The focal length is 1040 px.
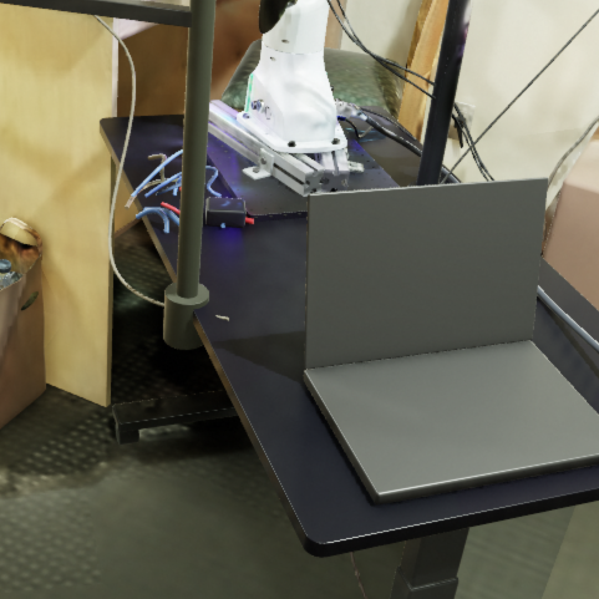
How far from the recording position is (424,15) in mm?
2770

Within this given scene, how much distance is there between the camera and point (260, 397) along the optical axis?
130.0 centimetres

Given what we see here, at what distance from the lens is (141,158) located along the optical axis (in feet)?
6.071

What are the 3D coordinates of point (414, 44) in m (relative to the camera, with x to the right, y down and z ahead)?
(0.310, -0.691, 2.814)

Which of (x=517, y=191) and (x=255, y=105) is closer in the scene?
(x=517, y=191)

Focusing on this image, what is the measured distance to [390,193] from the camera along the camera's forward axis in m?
1.290

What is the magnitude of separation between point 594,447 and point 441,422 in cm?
18.7

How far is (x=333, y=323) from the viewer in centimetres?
131.8

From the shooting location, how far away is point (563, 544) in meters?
2.199

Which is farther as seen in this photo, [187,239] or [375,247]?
[187,239]

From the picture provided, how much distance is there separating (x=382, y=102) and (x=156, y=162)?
33.58 inches

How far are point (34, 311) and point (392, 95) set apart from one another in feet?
3.356

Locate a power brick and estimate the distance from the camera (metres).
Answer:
(233, 212), 1.650 metres

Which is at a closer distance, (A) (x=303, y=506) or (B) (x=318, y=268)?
(A) (x=303, y=506)

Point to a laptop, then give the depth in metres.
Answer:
(367, 269), 1.312 metres

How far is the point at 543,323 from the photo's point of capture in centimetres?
152.0

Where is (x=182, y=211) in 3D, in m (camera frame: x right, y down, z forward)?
(-0.157, -0.119, 1.394)

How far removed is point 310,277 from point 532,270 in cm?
32.3

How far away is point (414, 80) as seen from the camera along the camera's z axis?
7.916 ft
